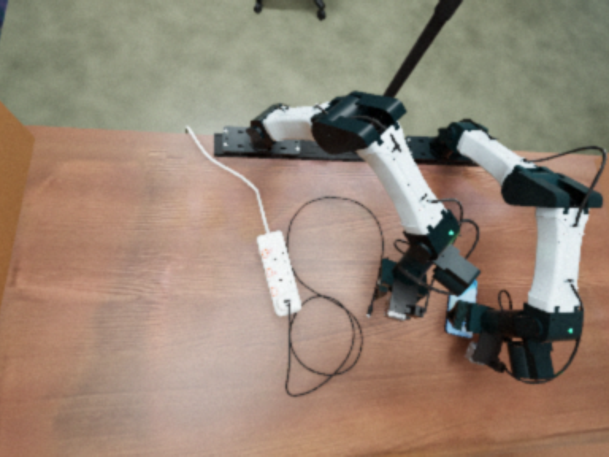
> Please identify which of the point at (238, 69) and the white socket strip near (281, 273) is nearest the camera.
The white socket strip near (281, 273).
> What is the true 3D distance from the point at (400, 384) to the point at (303, 411)?
~24.3 cm.
> Camera distance of the point at (419, 138)?
~95.3 cm.
> Distance from camera to the point at (400, 384): does it exceed 60 cm? Write 1 for yes and 0 for no.
1
> Camera-to-point at (132, 445) range?
~70.6 cm.
> Checking: how far is the point at (26, 278) from my camera right now?
~75.4 cm.
> Camera-wise, the point at (386, 221) or the point at (303, 411), which is closer?
The point at (303, 411).
